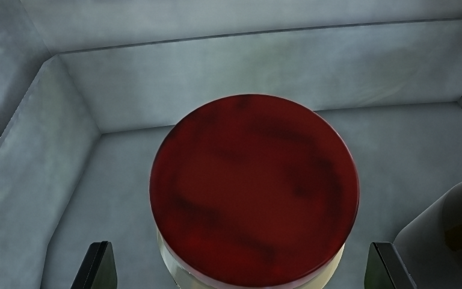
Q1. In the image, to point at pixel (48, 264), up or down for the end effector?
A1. down

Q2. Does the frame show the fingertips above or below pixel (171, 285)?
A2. above

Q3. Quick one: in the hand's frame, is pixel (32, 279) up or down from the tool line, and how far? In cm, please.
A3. down by 8.7 cm

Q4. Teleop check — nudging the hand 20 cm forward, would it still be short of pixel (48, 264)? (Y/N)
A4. N

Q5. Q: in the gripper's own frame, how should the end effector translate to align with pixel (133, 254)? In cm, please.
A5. left by 6.8 cm / down by 9.0 cm

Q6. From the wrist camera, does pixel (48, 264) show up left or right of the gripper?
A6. left

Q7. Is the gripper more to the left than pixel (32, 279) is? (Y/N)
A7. N

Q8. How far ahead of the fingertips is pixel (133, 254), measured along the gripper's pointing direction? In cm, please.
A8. 8.1 cm

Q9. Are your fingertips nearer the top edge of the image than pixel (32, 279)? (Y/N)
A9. Y

